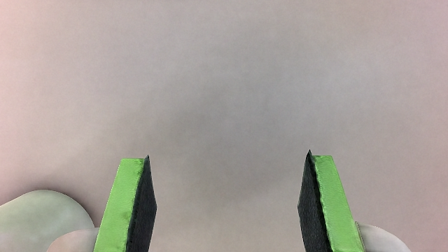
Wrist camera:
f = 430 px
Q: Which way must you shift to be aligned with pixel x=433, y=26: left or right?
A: right
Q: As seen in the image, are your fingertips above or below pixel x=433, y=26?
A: below
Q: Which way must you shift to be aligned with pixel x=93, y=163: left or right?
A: left
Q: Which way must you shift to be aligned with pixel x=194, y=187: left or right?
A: left
